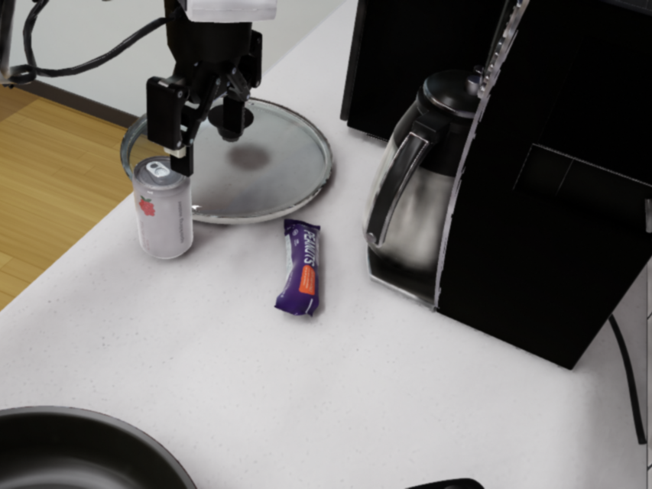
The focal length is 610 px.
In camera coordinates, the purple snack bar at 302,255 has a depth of 671 millimeters.
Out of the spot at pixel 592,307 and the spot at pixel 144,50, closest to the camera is the spot at pixel 592,307.
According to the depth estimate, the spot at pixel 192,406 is 554 millimeters from the camera.
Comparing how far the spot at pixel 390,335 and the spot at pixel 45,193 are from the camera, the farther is the spot at pixel 45,193.
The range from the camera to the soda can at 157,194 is 607 millimeters.
